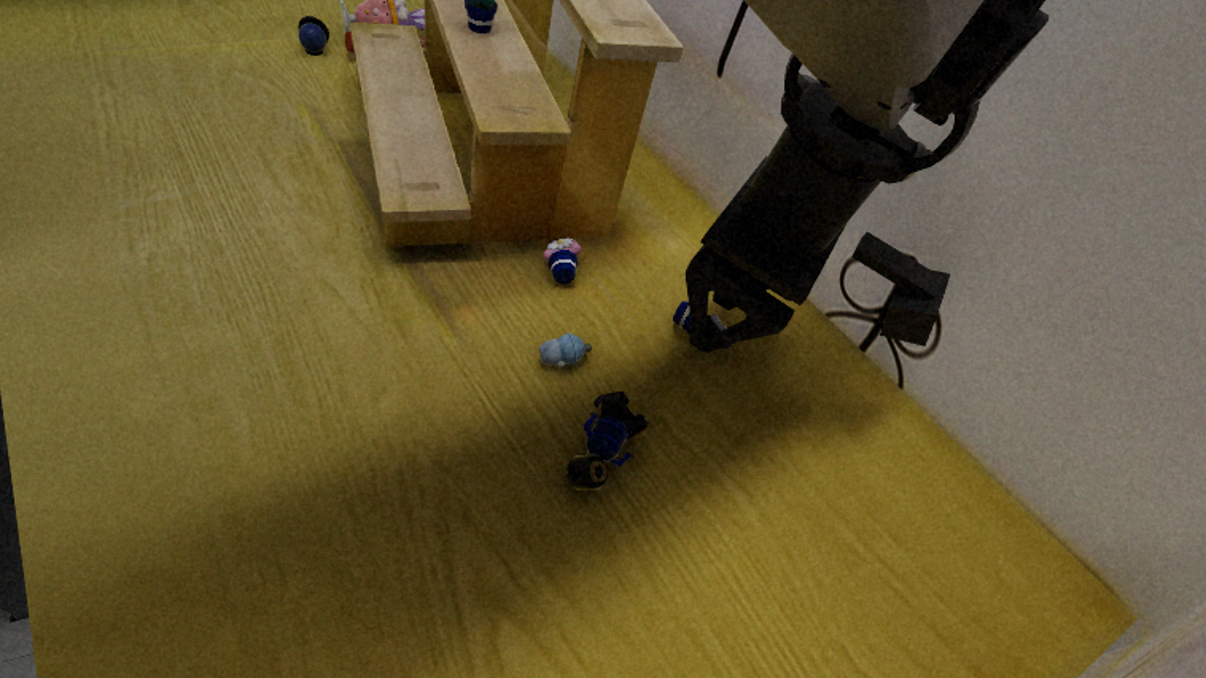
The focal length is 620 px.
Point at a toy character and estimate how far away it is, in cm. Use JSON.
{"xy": [614, 417], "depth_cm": 37.2}
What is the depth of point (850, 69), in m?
0.242
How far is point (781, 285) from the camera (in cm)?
33.4
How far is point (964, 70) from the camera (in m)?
0.251
